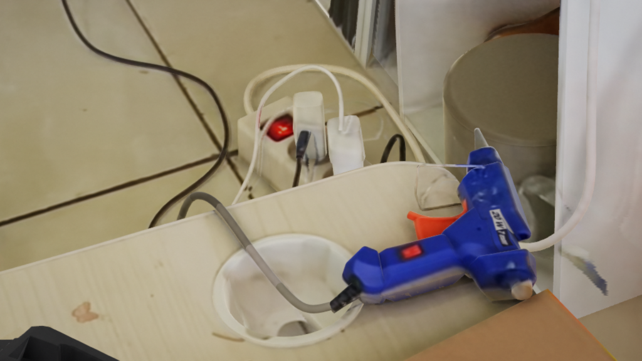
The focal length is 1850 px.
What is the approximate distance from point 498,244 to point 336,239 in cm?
9.7

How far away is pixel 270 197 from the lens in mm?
1047

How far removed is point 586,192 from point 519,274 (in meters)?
0.22

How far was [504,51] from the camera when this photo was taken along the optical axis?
134.8 centimetres

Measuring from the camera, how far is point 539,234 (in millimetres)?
1326

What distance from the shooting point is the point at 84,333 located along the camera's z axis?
976mm

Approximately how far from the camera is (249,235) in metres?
1.02

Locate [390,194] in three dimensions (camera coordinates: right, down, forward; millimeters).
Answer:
(39, 8, 1043)

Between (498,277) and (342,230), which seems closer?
(498,277)

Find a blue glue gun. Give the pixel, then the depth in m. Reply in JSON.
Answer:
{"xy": [439, 245], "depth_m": 0.975}

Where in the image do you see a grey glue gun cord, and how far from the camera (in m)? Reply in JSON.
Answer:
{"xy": [182, 214], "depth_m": 1.097}

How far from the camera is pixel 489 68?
133.5 cm

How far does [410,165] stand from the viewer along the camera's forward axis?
3.477 feet

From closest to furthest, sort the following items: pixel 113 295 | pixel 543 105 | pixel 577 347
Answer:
pixel 577 347 < pixel 113 295 < pixel 543 105

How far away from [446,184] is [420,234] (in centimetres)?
6.0

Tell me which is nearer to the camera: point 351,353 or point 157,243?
point 351,353

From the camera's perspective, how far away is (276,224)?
40.56 inches

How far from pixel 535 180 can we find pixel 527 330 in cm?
35.5

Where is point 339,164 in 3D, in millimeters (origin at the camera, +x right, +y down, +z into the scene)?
(13, -11, 1331)
